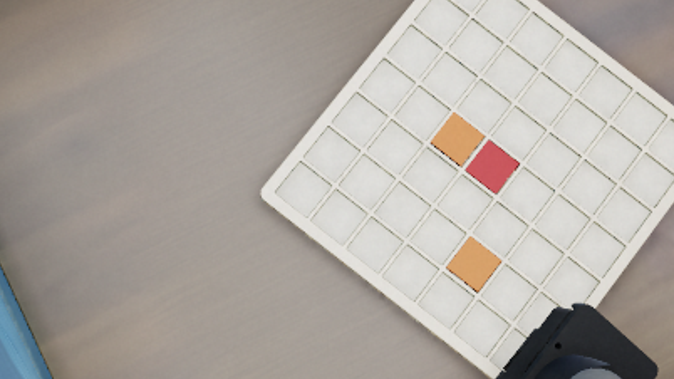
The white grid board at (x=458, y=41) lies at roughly 104.0 cm from the camera.
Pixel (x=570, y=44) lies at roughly 104.5 cm from the camera.
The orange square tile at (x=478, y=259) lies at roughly 101.5 cm from the camera.
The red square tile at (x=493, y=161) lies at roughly 102.6 cm from the camera.
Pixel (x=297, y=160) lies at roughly 101.7 cm from the camera.
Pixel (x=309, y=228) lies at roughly 101.0 cm from the camera.
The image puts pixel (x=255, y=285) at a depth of 101.0 cm.
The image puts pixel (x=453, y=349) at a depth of 100.8 cm.
